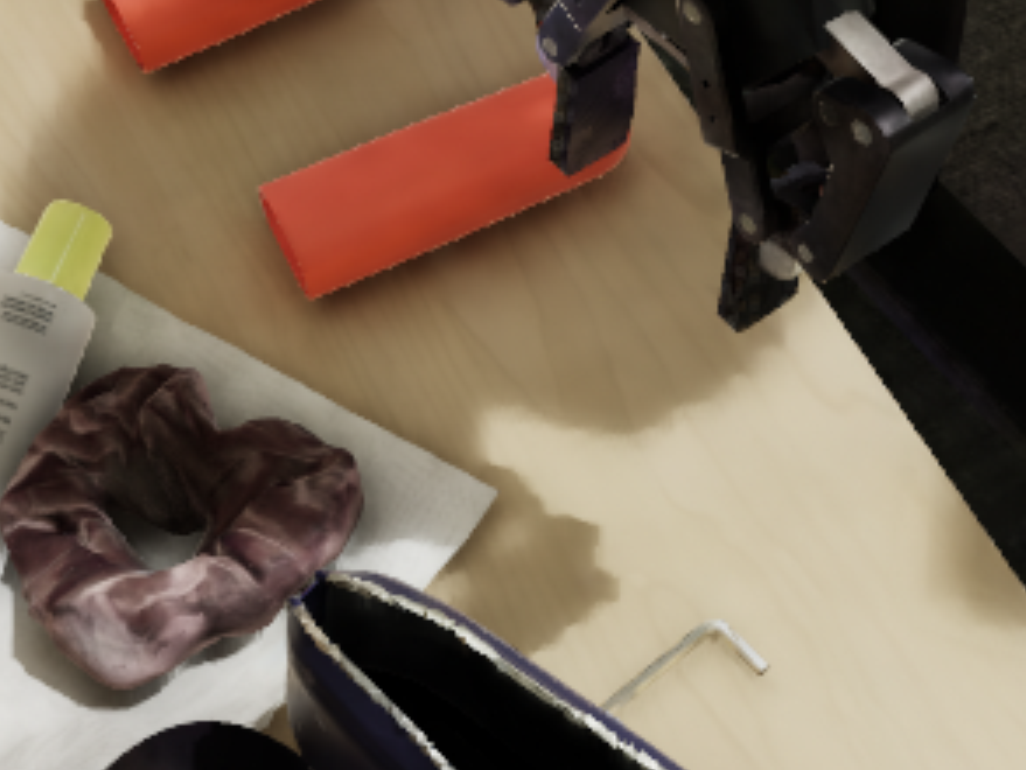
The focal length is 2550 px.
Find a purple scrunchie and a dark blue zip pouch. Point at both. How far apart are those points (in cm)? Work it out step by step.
Purple scrunchie: pixel (134, 631), depth ≈ 69.6 cm
Dark blue zip pouch: pixel (418, 761), depth ≈ 57.0 cm
Offset across the image ≈ 8.4 cm
Depth offset = 69.6 - 57.0 = 12.6 cm
Distance = √(offset across the image² + depth offset²) = √(8.4² + 12.6²) = 15.1 cm
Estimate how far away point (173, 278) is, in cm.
79.1
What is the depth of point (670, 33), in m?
0.58
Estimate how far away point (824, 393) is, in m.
0.76
